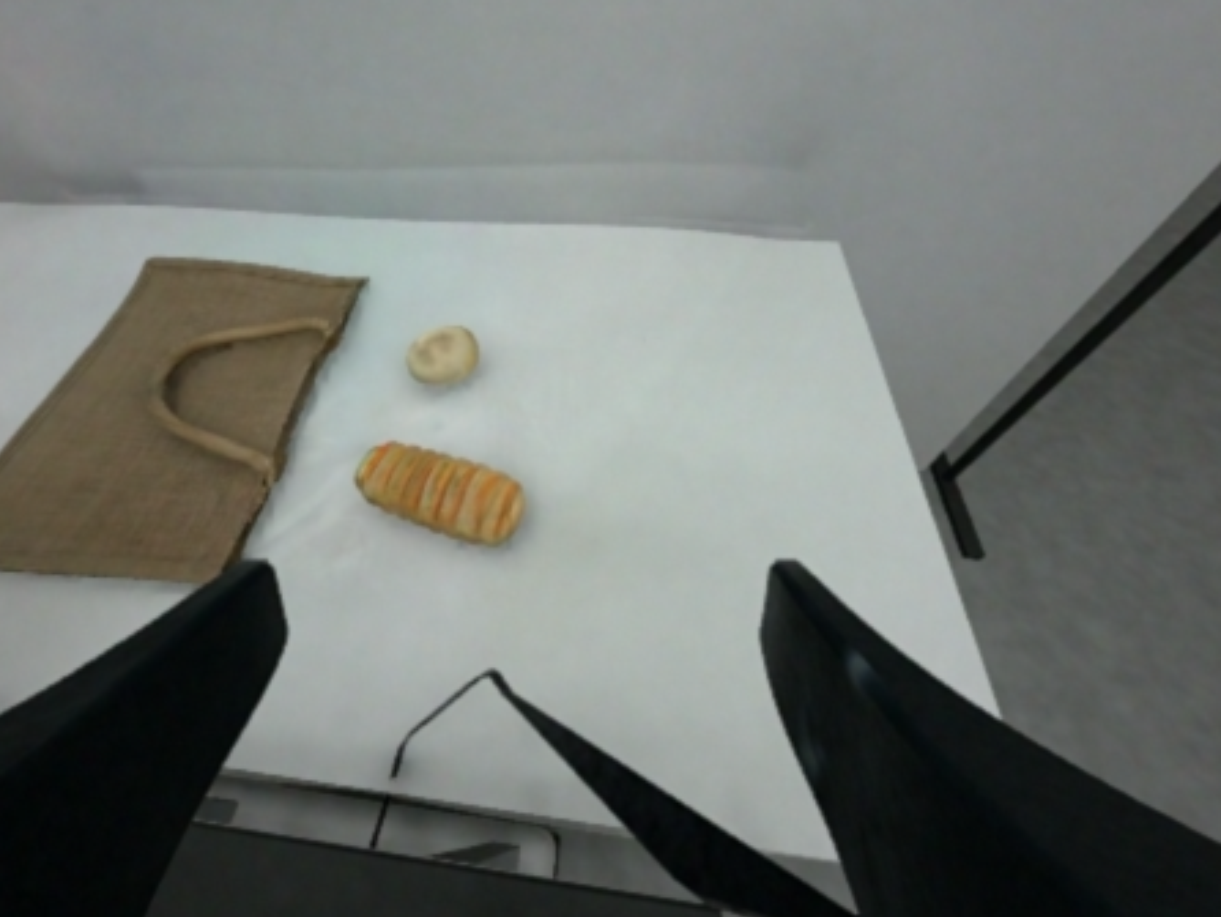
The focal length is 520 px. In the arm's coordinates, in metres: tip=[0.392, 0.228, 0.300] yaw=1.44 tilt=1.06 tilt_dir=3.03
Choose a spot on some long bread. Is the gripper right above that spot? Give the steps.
Long bread: pixel (403, 480)
Going straight down, the gripper lands at: (565, 750)
Error right in the image: about -0.133 m
Error up in the image: about 0.184 m
Image right, in the arm's axes = (cos(yaw), sin(yaw)) = (cos(1.44), sin(1.44)) = (0.130, 0.991)
Image up, in the arm's axes = (-sin(yaw), cos(yaw)) = (-0.991, 0.130)
Move = error right * image right + error up * image up = -0.133 * (0.130, 0.991) + 0.184 * (-0.991, 0.130) = (-0.200, -0.108) m
Goal = tip + move = (0.392, 0.228) + (-0.200, -0.108) = (0.192, 0.120) m
Length of the move = sqrt((-0.200)^2 + (-0.108)^2) = 0.227 m
Lined up (within 0.02 m)? 0.227 >= 0.02, so no
